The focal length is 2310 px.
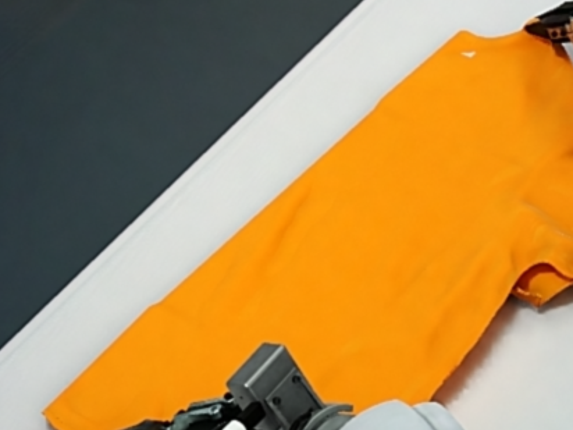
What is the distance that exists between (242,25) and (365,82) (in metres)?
1.21

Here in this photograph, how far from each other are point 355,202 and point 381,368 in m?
0.18

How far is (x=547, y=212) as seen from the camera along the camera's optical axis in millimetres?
1819

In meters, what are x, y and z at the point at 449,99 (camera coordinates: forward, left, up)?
(1.926, -0.136, 0.096)

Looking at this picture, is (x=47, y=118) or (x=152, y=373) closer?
(x=152, y=373)

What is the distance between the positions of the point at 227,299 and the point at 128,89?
133.7 centimetres

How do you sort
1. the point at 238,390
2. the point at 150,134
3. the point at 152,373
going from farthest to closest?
the point at 150,134 → the point at 152,373 → the point at 238,390

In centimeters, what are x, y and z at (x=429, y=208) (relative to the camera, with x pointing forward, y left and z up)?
(183.1, -11.3, 0.6)

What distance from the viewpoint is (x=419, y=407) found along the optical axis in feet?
4.69

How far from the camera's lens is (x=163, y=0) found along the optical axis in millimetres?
3202

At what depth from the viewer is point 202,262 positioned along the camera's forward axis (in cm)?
183.0

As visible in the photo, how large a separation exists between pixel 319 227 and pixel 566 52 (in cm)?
28.1

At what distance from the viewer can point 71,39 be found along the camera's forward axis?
10.352ft

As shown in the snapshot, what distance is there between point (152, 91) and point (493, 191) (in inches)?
51.18

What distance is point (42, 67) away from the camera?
3.12m

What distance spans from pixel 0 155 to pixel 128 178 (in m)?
0.18

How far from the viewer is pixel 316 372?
5.627 feet

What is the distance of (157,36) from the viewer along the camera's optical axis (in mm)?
3151

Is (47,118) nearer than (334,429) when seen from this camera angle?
No

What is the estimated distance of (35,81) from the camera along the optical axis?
310.1 centimetres

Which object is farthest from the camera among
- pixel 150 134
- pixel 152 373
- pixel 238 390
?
pixel 150 134

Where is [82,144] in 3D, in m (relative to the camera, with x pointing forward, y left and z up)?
(3.014, 0.266, 0.093)
